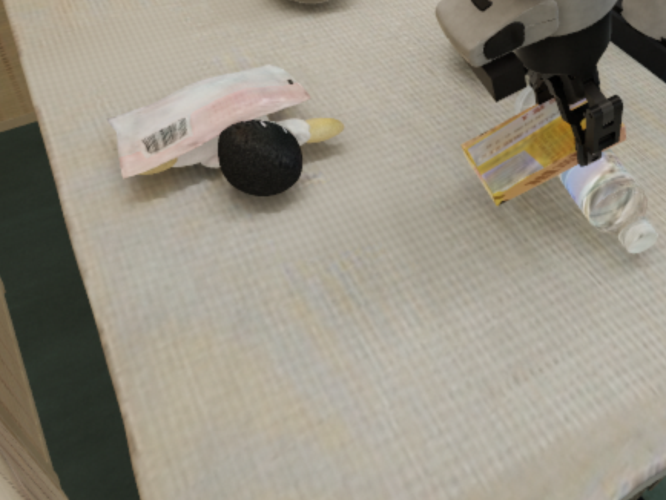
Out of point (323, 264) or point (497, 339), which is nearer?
point (497, 339)

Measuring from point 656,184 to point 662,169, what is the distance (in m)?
0.029

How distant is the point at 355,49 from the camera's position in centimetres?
80.2

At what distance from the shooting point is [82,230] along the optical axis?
1.966ft

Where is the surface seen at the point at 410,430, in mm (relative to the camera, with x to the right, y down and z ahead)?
(60, 138, 492)

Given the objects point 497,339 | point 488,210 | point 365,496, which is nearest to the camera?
point 365,496

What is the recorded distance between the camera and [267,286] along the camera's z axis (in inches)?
22.42

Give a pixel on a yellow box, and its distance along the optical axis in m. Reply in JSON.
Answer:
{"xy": [527, 164], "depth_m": 0.578}

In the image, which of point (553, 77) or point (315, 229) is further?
point (315, 229)

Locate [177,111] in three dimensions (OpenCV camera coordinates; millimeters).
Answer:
(-159, -142, 643)

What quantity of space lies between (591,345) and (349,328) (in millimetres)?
209

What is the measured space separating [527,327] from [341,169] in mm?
248

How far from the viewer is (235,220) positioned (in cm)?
61.6

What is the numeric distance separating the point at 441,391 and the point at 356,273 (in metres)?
0.132

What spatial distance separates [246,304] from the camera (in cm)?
55.6

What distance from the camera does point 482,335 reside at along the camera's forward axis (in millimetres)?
547

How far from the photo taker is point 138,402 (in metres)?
0.497

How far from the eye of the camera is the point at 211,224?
24.04 inches
